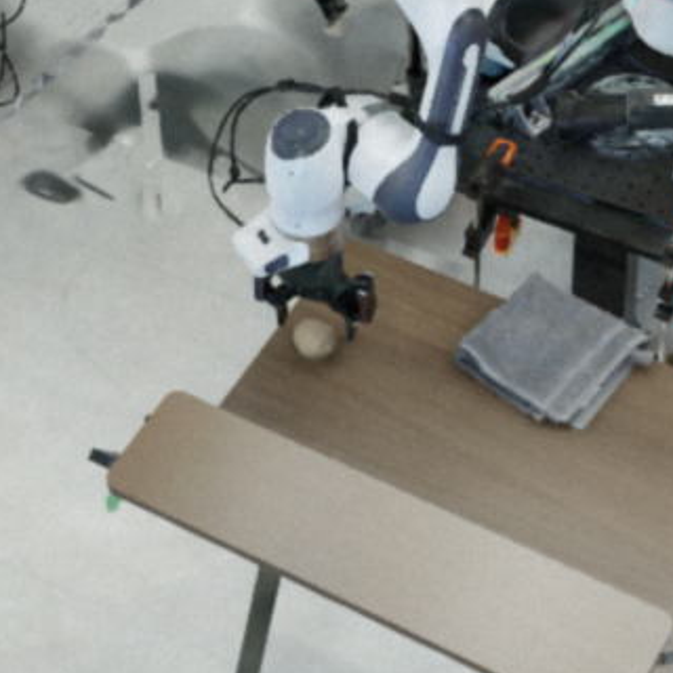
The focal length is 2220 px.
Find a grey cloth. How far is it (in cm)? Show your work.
Pixel: (573, 366)
Opposite edges: (491, 311), (613, 392)
Apparent size = √((613 − 491)² + (392 − 311)²) = 146 px
True size ≈ 17.9 cm
Distance = focal length × true size / apparent size = 2220 × 17.9 / 146 = 272.2 cm
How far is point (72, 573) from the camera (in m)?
3.400
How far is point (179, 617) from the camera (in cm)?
333.0
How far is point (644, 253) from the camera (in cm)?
273.5
